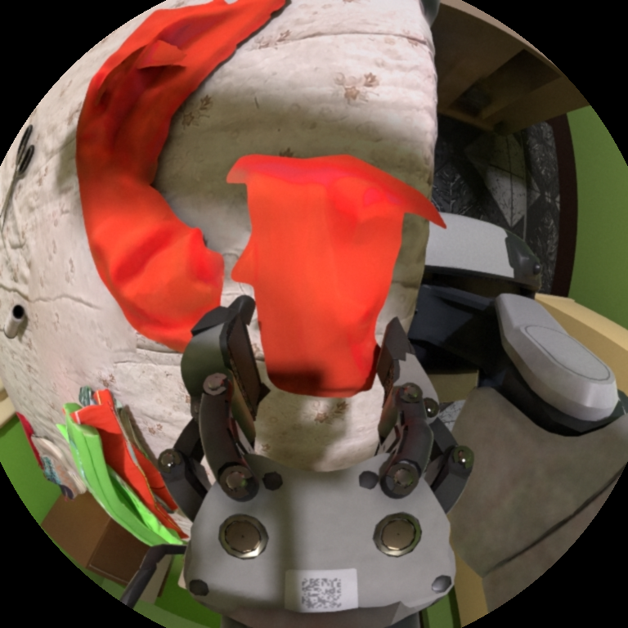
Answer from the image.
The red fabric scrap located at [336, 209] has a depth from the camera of 107 mm.
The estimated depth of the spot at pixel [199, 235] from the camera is 176 mm.
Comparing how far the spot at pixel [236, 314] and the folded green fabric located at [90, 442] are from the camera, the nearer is the spot at pixel [236, 314].
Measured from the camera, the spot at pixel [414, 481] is 47 mm away.
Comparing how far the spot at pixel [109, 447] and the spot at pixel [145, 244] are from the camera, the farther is the spot at pixel [109, 447].
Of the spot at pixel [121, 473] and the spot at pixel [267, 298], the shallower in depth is the spot at pixel [267, 298].
